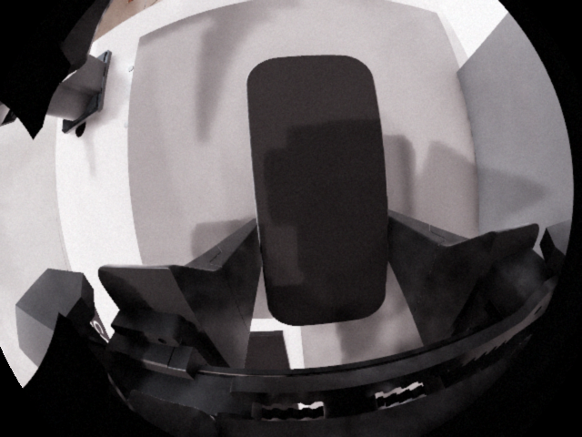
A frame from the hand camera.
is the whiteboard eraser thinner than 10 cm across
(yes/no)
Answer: Yes.
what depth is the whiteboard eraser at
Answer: 9.0 cm.
